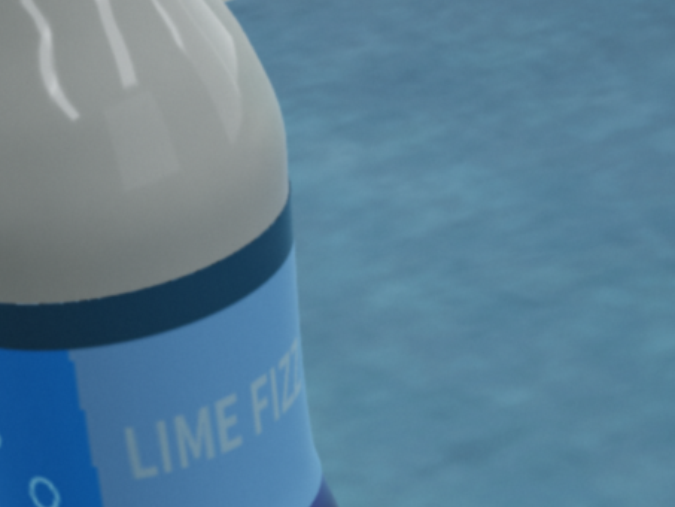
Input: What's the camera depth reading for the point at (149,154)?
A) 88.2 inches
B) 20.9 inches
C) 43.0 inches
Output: B
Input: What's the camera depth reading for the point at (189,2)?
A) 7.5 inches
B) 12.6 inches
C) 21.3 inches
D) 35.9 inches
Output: C
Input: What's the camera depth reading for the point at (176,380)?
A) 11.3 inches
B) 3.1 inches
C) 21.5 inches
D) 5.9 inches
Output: C
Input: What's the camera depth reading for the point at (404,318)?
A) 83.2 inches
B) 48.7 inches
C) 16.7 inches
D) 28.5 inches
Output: D
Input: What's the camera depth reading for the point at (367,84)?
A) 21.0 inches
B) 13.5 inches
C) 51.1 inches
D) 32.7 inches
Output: D
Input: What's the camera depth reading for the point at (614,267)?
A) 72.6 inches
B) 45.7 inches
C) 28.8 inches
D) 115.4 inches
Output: C
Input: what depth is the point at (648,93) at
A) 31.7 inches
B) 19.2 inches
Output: A
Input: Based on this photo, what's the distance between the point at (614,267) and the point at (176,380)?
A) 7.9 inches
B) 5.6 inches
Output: A
